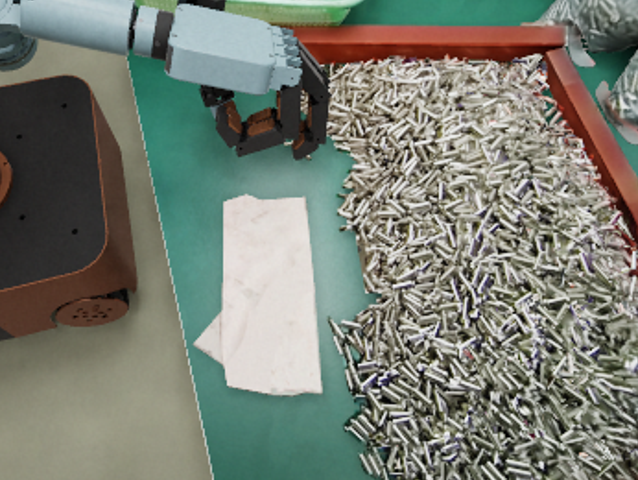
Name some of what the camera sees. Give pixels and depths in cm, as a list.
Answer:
- red brown rail (565,76): 68.6 cm

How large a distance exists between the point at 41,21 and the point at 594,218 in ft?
1.658

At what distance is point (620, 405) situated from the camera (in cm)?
53.2

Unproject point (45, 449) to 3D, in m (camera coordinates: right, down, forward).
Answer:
(-0.544, 0.416, 1.251)

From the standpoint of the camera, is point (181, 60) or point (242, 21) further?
point (242, 21)

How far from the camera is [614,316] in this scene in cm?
55.4

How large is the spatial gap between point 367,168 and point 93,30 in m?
0.293

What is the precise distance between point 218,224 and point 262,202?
0.164 feet

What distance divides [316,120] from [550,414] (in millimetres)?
330

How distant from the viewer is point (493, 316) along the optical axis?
543mm

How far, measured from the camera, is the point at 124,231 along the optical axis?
130.8 cm

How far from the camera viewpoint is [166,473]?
1.235 meters

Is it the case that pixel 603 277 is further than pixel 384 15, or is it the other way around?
pixel 384 15

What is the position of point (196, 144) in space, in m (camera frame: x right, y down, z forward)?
(-0.133, -0.103, 0.680)

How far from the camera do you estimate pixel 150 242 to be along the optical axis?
4.747 feet

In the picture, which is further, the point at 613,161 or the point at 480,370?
the point at 613,161

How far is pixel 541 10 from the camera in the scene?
76.3cm

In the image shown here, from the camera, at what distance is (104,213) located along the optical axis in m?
1.162
